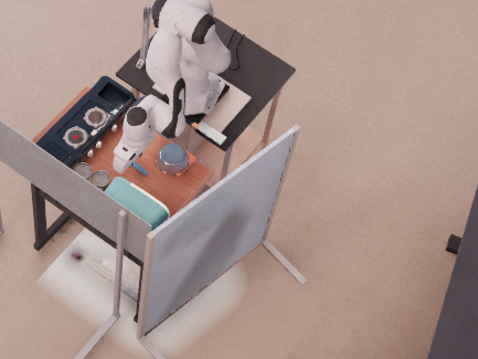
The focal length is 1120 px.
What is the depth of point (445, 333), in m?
3.856
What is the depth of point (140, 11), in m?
5.323
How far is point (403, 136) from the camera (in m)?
5.142
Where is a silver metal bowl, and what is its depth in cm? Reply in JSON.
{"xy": [177, 158], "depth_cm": 403.2}
